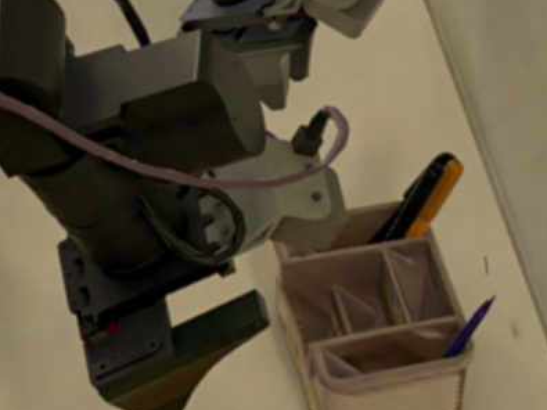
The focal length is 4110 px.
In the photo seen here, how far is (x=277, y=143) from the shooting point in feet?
7.207

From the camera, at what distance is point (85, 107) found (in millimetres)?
2103

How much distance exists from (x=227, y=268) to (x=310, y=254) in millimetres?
490

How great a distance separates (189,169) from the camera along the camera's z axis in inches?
83.33

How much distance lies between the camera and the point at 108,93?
82.75 inches

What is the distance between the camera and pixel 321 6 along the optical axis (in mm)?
2557

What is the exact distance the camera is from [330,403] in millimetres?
2581

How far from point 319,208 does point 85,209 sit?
12.7 cm

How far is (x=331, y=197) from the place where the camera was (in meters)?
2.192

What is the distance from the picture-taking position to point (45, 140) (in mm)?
2083

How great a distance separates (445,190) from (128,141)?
533 millimetres

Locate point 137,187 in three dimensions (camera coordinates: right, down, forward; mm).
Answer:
(-71, -9, 2153)

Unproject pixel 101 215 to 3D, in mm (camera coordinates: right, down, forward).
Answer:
(-90, 5, 2146)

